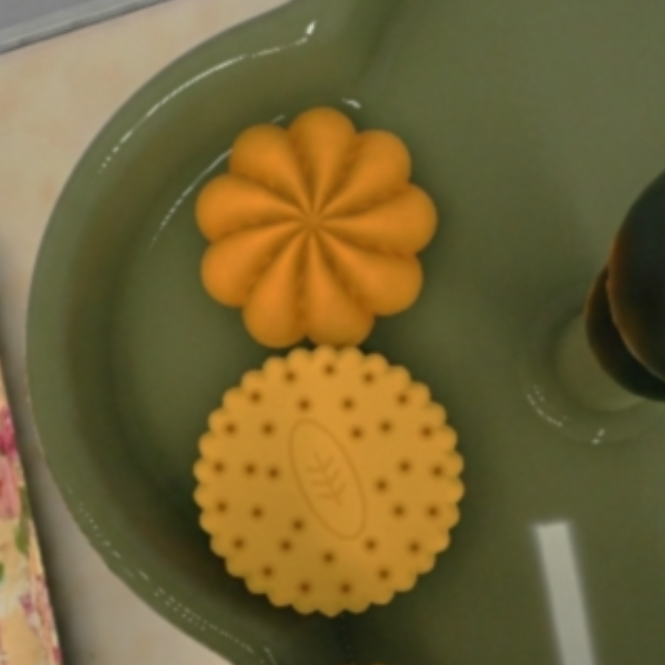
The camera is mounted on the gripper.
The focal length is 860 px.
From the image, the width of the round cookie @ column 306, row 466 is estimated at 5 centimetres.
The orange cookie @ column 295, row 272 is approximately 4 centimetres in width.
distance from the orange cookie @ column 295, row 272 to the round cookie @ column 306, row 466 is roughly 4 centimetres
